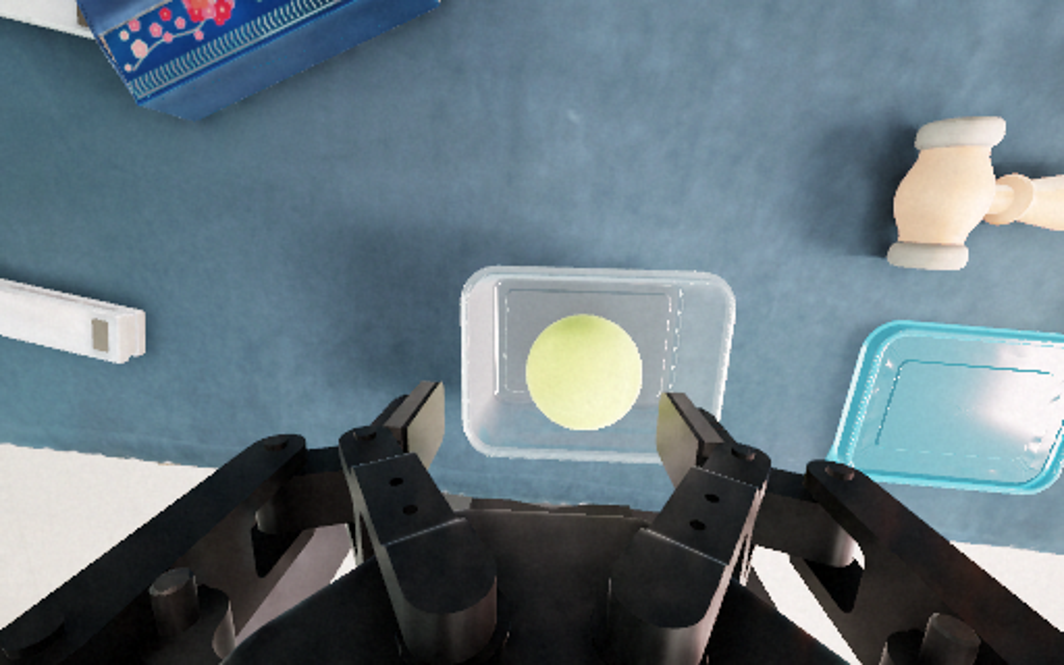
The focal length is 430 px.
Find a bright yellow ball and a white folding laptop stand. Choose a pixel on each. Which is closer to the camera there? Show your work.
Bright yellow ball: at (564, 370), depth ~ 21.7 cm
White folding laptop stand: at (25, 308), depth ~ 26.5 cm
Compare the depths: 21.7 < 26.5
Answer: bright yellow ball
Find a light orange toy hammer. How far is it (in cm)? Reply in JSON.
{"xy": [946, 192], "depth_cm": 21.5}
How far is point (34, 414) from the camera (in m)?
0.306
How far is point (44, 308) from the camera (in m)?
0.265
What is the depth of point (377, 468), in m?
0.082
